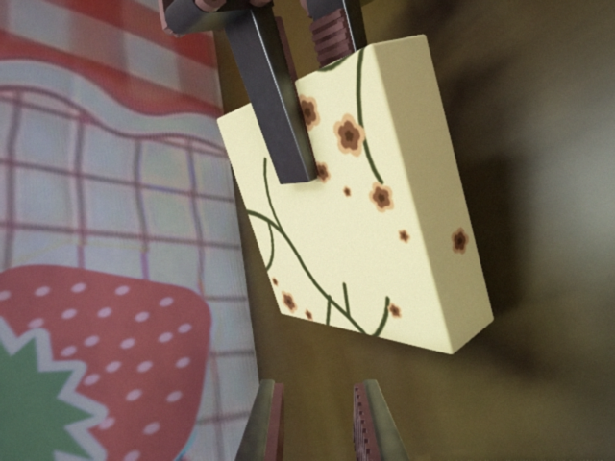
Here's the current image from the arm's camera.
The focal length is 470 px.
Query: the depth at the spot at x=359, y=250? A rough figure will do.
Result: 17 cm
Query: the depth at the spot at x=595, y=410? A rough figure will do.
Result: 17 cm
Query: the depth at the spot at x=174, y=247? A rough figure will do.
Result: 33 cm
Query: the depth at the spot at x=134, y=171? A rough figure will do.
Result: 33 cm
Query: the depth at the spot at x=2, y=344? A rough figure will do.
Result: 24 cm
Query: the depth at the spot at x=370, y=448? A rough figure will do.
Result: 12 cm
